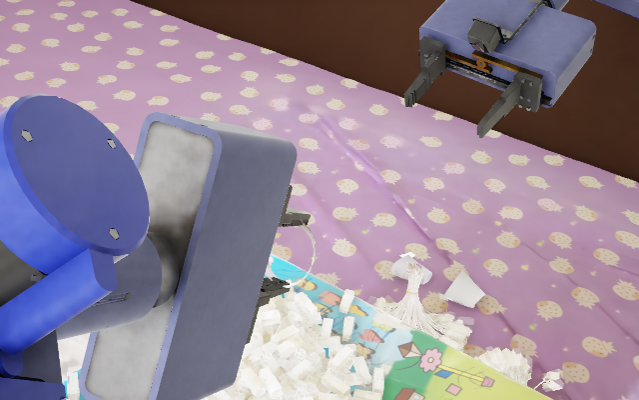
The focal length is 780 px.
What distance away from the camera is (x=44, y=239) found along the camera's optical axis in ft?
0.68

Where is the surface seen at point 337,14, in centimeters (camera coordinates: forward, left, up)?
(178.6, -4.2, 42.1)

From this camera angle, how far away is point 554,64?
2.385 ft

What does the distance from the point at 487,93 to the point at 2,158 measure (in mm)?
1558

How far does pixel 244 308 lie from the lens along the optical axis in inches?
17.20

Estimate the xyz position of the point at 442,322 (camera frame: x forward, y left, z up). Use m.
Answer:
(1.169, -0.184, -0.182)

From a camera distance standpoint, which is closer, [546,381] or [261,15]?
[546,381]

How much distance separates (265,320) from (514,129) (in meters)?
1.09

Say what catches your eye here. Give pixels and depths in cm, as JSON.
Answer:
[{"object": "heaped white connector", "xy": [341, 358], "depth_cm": 73.2}]

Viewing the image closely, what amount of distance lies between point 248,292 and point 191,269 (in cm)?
6.9

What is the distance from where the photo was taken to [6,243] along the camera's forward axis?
20.8cm

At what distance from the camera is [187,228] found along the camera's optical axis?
372 mm

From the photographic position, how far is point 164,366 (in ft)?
1.24

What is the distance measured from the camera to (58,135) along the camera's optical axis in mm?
223

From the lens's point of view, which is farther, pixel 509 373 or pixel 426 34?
pixel 509 373

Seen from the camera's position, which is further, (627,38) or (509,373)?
(627,38)

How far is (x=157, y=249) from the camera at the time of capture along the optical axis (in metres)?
0.36

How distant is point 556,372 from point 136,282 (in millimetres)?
888
